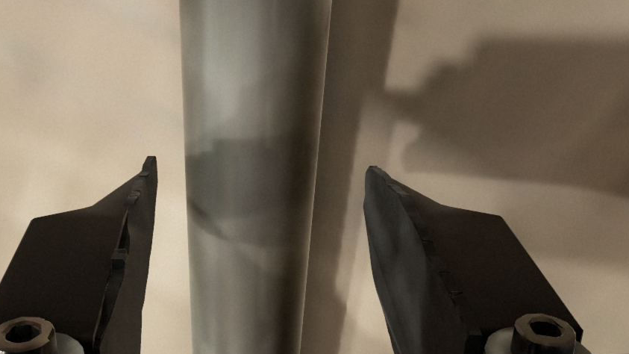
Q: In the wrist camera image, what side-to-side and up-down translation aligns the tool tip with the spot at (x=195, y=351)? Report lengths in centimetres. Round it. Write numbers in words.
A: one centimetre left; four centimetres down
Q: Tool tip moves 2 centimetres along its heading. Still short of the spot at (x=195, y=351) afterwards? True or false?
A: false
